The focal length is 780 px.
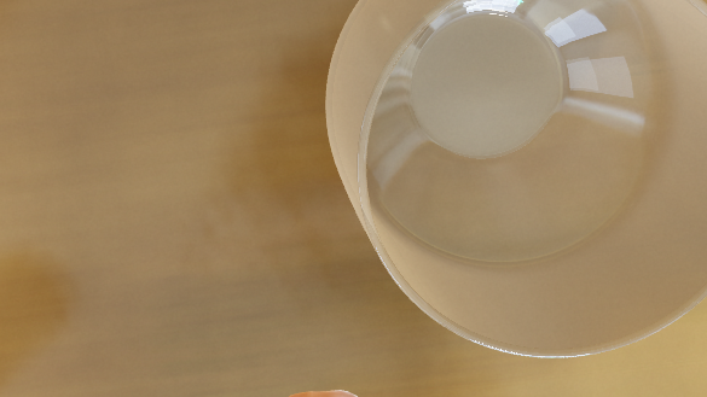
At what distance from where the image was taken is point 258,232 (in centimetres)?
25.3

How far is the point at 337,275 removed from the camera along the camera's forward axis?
256 millimetres

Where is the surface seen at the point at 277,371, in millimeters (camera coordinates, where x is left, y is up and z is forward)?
(25, -58, 266)

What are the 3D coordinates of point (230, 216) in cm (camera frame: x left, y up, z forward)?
(3.9, -0.6, 25.2)

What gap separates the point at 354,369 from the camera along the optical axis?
0.869ft

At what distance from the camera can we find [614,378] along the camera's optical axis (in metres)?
0.263

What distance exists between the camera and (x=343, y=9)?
9.16 inches

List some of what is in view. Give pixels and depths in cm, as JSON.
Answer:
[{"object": "clear glass", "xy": [469, 69], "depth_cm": 22.9}]

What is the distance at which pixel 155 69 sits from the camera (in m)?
0.240

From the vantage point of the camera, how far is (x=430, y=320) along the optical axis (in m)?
0.259

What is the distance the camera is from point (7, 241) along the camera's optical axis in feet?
0.841
